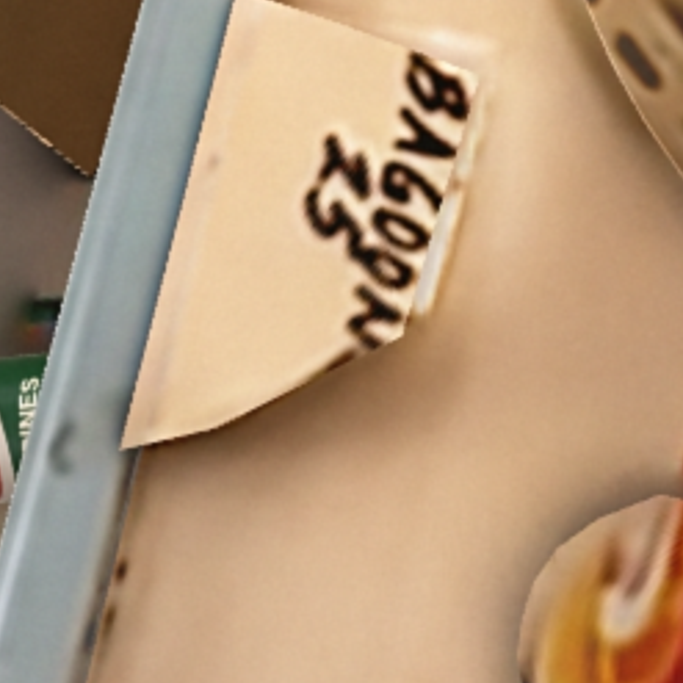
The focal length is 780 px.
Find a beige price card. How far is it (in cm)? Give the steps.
Position in the image: (277, 172)
Edges: (263, 403), (358, 30)
Size in pixels = √((358 - 263)² + (403 - 30)²) = 385 px
Actual size ≈ 7.3 cm
Distance from the camera = focal length · actual size / size in pixels = 780 · 7.3 / 385 = 14.8 cm
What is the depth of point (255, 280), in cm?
14.4
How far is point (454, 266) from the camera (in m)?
0.15
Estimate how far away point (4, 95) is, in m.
0.23
